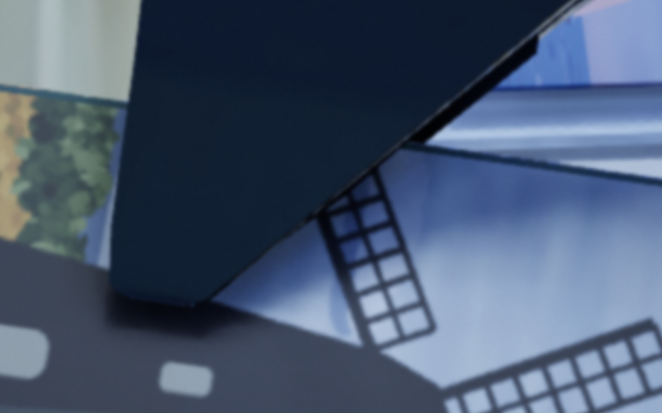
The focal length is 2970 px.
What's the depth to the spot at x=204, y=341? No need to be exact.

roughly 36 centimetres

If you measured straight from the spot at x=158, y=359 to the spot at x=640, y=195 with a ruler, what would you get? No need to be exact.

roughly 6 centimetres

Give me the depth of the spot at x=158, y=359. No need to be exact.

roughly 36 centimetres

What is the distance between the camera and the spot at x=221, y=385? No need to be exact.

roughly 36 centimetres

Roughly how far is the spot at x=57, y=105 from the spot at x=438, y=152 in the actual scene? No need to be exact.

roughly 5 centimetres

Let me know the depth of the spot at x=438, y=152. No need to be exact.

roughly 36 centimetres

